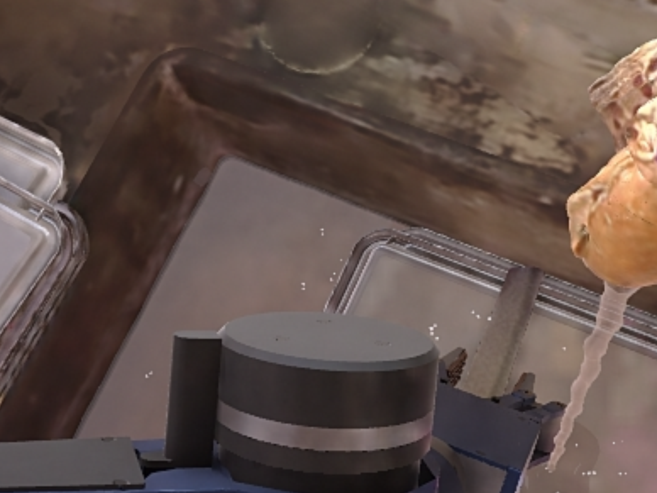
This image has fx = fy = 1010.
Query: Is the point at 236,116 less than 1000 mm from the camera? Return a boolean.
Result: True
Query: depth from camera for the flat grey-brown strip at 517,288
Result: Close to 671 mm.
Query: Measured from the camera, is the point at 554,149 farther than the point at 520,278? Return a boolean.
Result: False
